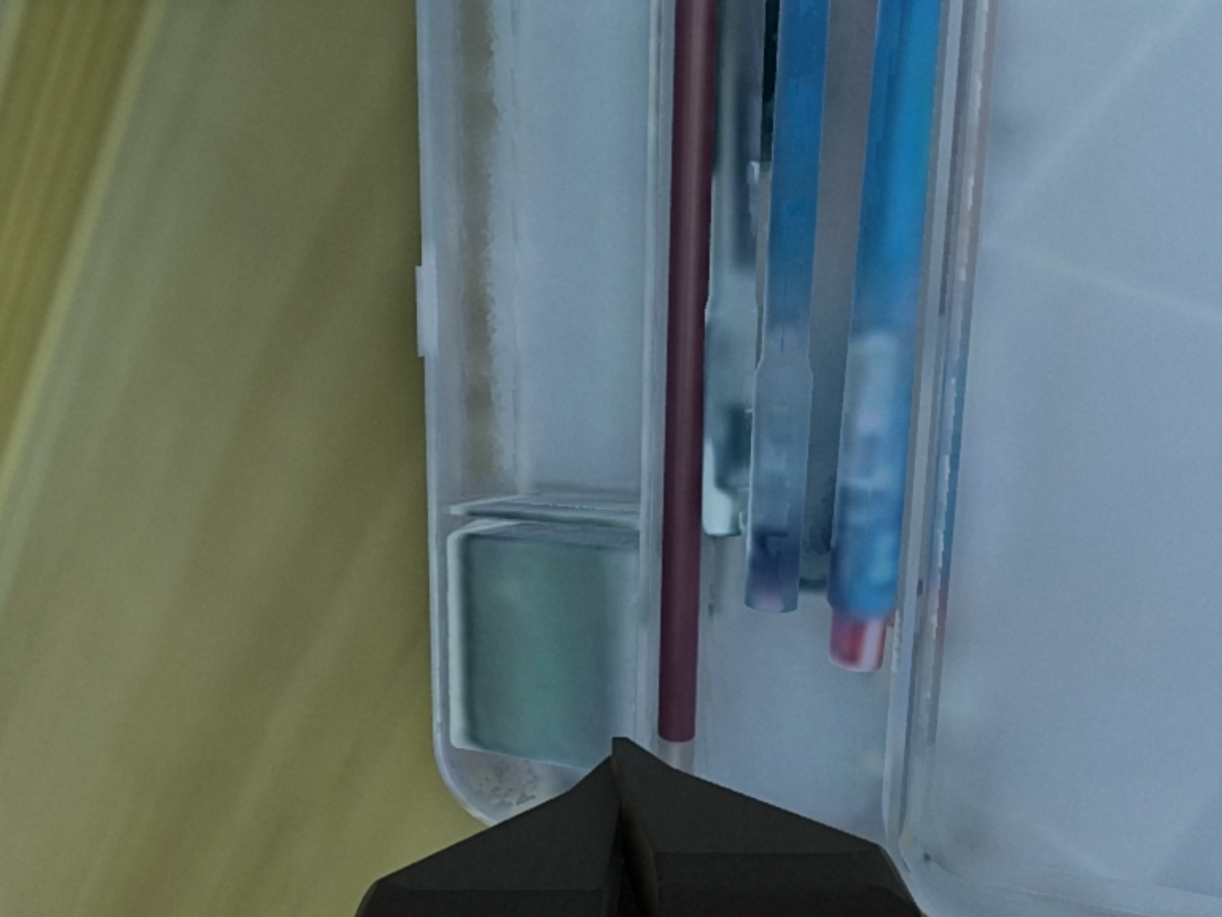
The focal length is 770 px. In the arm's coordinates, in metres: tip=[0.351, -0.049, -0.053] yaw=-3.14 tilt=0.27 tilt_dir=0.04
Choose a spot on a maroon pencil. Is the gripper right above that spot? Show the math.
Maroon pencil: pixel (688, 403)
Going straight down, the gripper lands at: (651, 714)
Offset right in the image ≈ 0.008 m
Offset up in the image ≈ 0.064 m
Image right, in the arm's axes = (cos(yaw), sin(yaw)) = (cos(-3.14), sin(-3.14)) = (-1.000, -0.002)
Image up, in the arm's axes = (-sin(yaw), cos(yaw)) = (0.002, -1.000)
Move = offset right × image right + offset up × image up = 0.008 × (-1.000, -0.002) + 0.064 × (0.002, -1.000) = (-0.008, -0.064) m
Target = tip + move = (0.351, -0.049) + (-0.008, -0.064) = (0.343, -0.113) m
Distance to move = √((-0.008)² + (-0.064)²) = 0.064 m
Lined up (within 0.02 m)? 0.064 ≥ 0.02, so no
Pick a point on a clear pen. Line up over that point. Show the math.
Clear pen: pixel (731, 132)
Going straight down, the gripper lands at: (651, 714)
Offset right in the image ≈ 0.014 m
Offset up in the image ≈ 0.109 m
Image right, in the arm's axes = (cos(yaw), sin(yaw)) = (cos(-3.14), sin(-3.14)) = (-1.000, -0.002)
Image up, in the arm's axes = (-sin(yaw), cos(yaw)) = (0.002, -1.000)
Move = offset right × image right + offset up × image up = 0.014 × (-1.000, -0.002) + 0.109 × (0.002, -1.000) = (-0.014, -0.109) m
Target = tip + move = (0.351, -0.049) + (-0.014, -0.109) = (0.337, -0.158) m
Distance to move = √((-0.014)² + (-0.109)²) = 0.110 m
Already lined up (within 0.02 m)? 0.110 ≥ 0.02, so no
